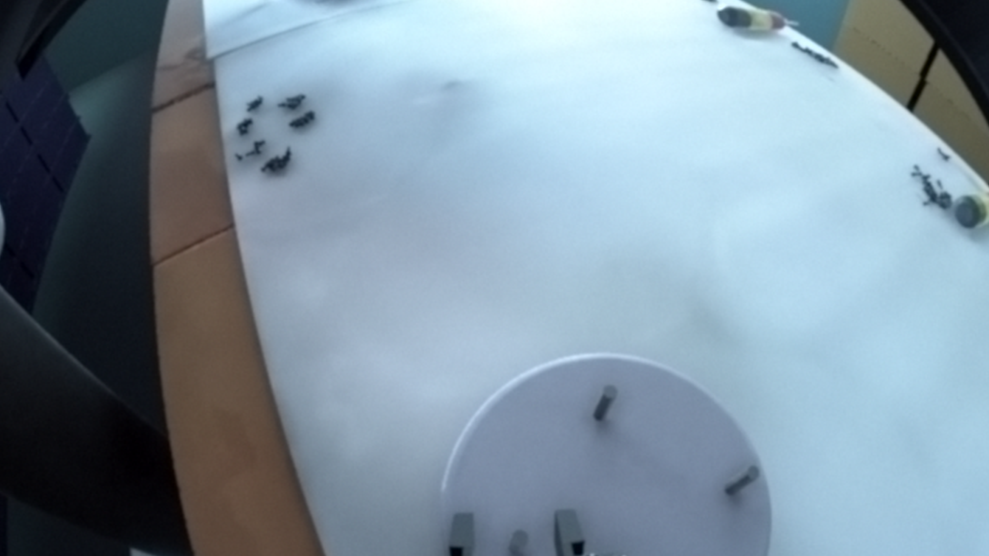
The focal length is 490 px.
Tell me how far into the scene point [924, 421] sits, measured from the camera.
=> 0.247 meters
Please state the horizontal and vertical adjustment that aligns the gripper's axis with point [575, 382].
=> Right by 0.030 meters; up by 0.034 meters
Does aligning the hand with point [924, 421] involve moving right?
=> Yes
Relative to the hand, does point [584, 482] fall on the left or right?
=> Right
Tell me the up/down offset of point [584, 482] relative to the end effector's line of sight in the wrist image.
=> Up by 0.003 meters
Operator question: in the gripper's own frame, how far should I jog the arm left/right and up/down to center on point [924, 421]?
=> Right by 0.317 meters; down by 0.011 meters
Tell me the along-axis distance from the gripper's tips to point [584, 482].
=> 0.028 meters
